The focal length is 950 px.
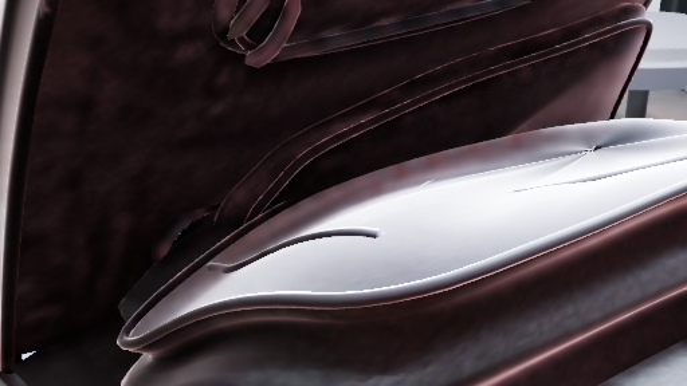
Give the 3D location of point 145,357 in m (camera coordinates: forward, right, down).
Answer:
(0.268, -0.055, 0.046)

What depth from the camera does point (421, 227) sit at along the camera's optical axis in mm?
230

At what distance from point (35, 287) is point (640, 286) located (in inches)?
7.01

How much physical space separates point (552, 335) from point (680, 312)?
7.3 cm

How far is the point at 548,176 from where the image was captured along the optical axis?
0.302m

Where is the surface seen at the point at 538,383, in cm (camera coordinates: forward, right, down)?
(23.7, 4.8, 4.7)

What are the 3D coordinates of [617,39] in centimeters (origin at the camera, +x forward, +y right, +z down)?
(40.4, 11.6, -6.5)

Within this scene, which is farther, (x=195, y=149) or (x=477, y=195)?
(x=195, y=149)

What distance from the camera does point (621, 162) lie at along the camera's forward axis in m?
0.311

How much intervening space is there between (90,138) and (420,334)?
0.112m

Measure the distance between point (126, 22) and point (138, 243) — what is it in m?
0.085

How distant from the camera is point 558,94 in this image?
0.391m

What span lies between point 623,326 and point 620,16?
0.187 m

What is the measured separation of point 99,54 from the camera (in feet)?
0.802

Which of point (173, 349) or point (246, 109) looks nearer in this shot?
point (173, 349)

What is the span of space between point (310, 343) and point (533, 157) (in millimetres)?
144

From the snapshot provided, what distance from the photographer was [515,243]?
222mm

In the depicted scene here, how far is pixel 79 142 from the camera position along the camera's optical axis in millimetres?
262

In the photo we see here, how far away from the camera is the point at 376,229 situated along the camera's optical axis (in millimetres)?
228

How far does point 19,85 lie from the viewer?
248mm

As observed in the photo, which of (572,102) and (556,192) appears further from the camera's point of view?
(572,102)

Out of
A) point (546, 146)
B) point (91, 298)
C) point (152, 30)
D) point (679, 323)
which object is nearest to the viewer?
point (152, 30)

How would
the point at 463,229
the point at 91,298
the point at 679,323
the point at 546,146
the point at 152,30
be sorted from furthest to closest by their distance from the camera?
the point at 546,146 → the point at 91,298 → the point at 679,323 → the point at 152,30 → the point at 463,229
